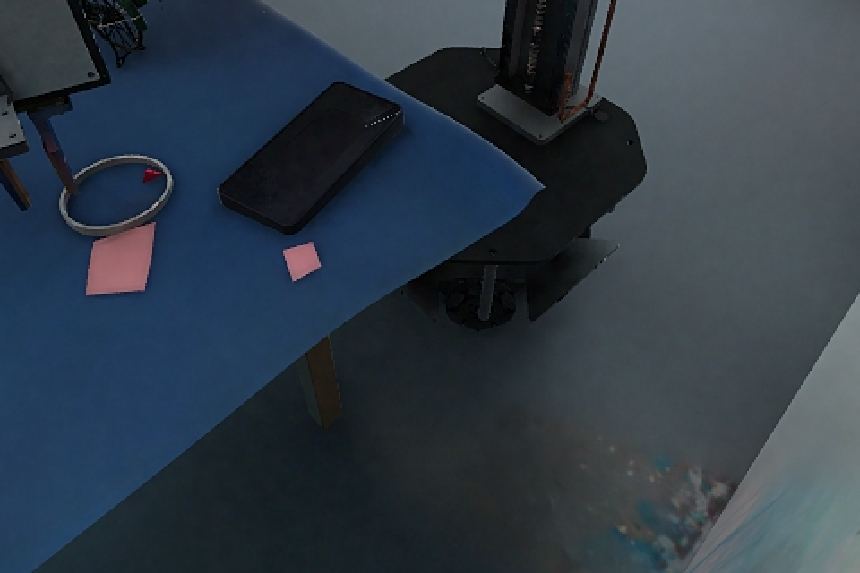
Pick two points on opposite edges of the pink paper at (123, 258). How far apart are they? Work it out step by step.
Real size ≈ 4.4 cm
Edge pixels: (91, 255), (150, 261)
Apparent size = √((150 − 91)² + (261 − 255)²) = 59 px
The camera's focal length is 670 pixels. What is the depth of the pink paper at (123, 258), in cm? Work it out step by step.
Distance from the camera = focal length × real size / apparent size = 670 × 4.4 / 59 = 50.0 cm
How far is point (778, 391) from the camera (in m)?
1.291
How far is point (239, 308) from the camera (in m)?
0.459
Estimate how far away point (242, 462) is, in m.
1.158
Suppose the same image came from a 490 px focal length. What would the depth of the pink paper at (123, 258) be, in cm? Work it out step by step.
Distance from the camera = focal length × real size / apparent size = 490 × 4.4 / 59 = 36.5 cm
